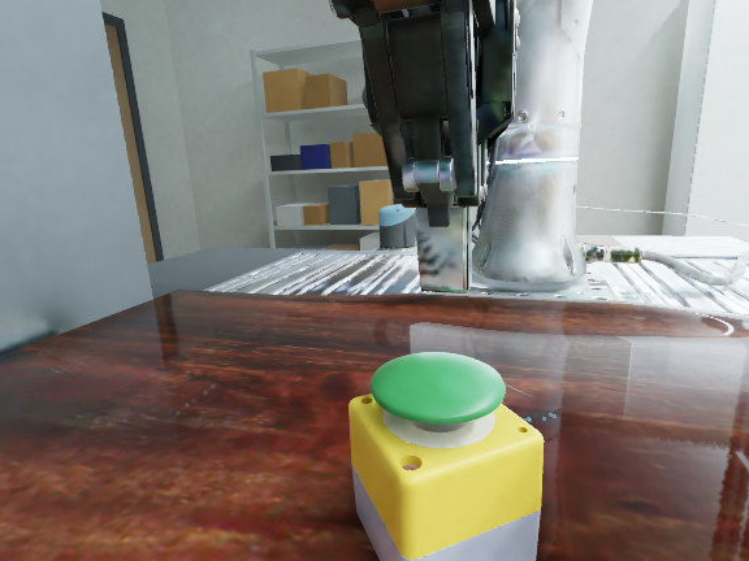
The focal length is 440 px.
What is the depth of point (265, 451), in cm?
29.4
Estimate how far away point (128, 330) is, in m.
0.544
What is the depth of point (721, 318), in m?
0.472
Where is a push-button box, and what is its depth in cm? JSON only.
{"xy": [477, 474], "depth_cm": 17.4}
